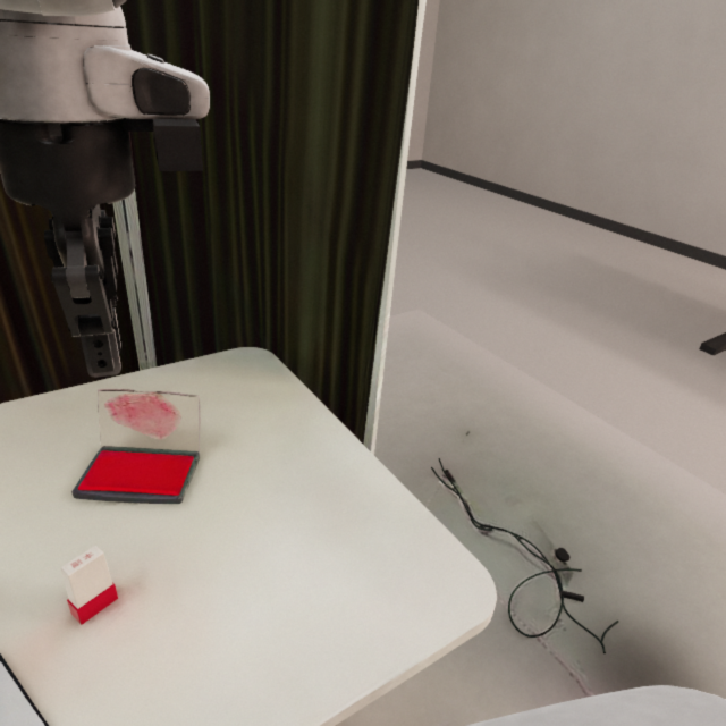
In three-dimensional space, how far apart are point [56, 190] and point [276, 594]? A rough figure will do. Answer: approx 41 cm
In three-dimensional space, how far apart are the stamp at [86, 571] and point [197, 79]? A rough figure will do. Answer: approx 41 cm
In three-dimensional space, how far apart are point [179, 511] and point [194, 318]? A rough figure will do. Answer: approx 48 cm
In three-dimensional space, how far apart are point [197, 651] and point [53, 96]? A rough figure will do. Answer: approx 44 cm
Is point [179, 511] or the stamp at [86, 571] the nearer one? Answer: The stamp at [86, 571] is closest.
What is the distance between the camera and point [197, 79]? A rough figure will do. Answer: Roughly 33 cm.
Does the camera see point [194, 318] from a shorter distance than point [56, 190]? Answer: No.
